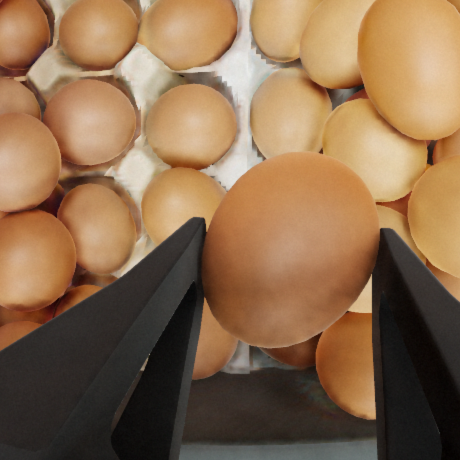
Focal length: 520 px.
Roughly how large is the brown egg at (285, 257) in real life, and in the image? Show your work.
Real size ~ 4.3 cm
Opposite edges: (244, 341), (335, 159)
Size in pixels = sqrt((335 - 244)**2 + (341 - 159)**2) = 203 px
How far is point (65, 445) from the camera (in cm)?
4.8
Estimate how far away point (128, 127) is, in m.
0.226
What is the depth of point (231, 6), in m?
0.243
